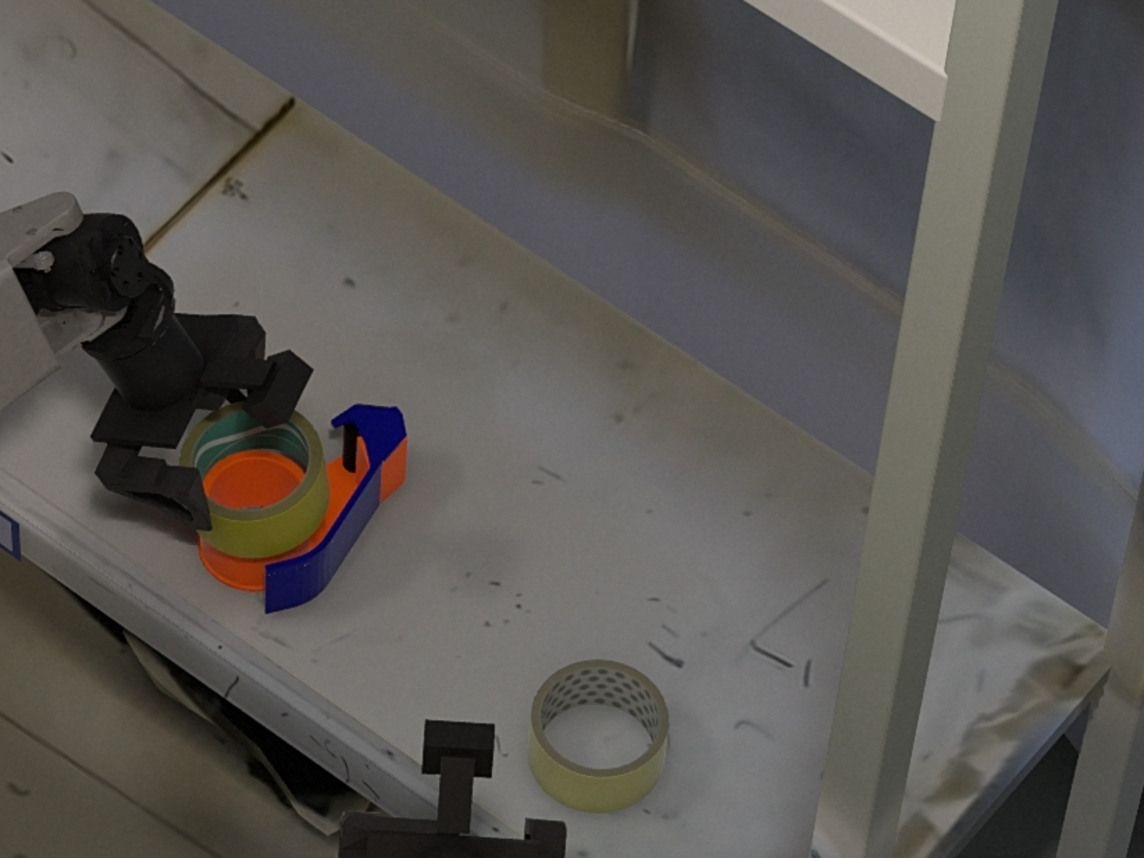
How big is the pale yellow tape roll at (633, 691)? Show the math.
Actual size: about 9.9 cm
Edges: (590, 813), (605, 660)
Size in pixels = sqrt((605 - 590)^2 + (813 - 660)^2) = 154 px
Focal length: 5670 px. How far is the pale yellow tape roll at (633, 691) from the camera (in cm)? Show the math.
Depth = focal length * actual size / size in pixels = 5670 * 9.9 / 154 = 364.5 cm
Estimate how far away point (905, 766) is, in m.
3.291
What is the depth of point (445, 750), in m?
3.358
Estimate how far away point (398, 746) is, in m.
3.671
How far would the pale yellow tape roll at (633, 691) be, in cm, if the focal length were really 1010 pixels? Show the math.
Depth = focal length * actual size / size in pixels = 1010 * 9.9 / 154 = 64.9 cm
